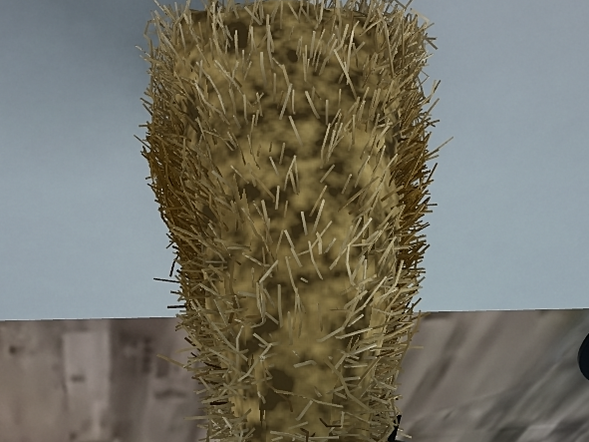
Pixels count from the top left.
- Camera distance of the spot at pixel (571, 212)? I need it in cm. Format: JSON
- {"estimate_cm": 23.7}
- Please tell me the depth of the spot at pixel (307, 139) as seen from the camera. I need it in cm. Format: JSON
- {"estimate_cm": 10.1}
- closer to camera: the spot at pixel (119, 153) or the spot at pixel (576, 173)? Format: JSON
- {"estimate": "spot at pixel (119, 153)"}
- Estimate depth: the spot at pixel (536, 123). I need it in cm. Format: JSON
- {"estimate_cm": 20.5}
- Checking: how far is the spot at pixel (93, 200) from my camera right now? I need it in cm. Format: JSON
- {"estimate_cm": 19.8}
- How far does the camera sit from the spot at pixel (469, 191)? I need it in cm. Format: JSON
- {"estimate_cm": 22.1}
